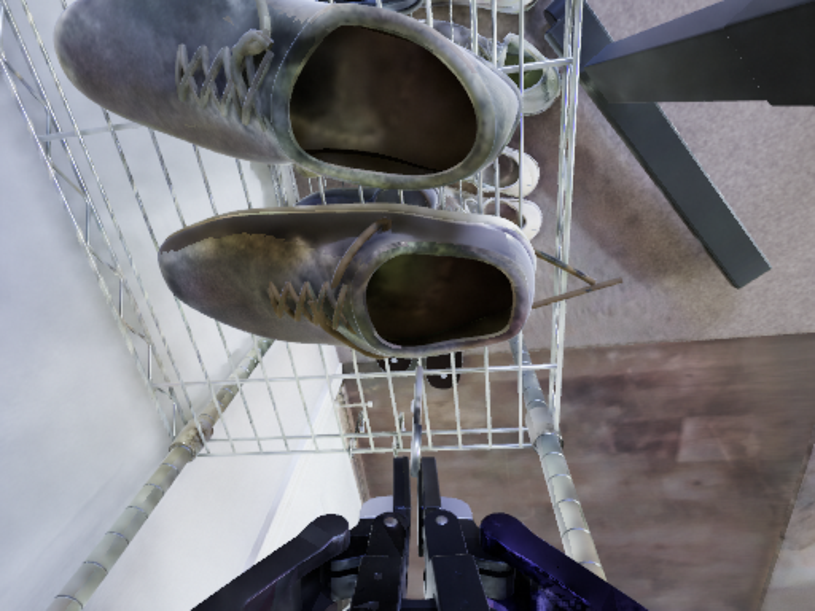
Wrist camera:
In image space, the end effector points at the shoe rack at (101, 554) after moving down.
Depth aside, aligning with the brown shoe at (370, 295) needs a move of 1.2 in left and 2.3 in up.
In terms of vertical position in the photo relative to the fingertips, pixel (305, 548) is further down.
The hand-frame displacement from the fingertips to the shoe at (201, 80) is 4.3 in left, 7.3 in up and 2.5 in forward.
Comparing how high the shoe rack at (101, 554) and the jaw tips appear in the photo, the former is lower.
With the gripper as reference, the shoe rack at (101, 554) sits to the left.
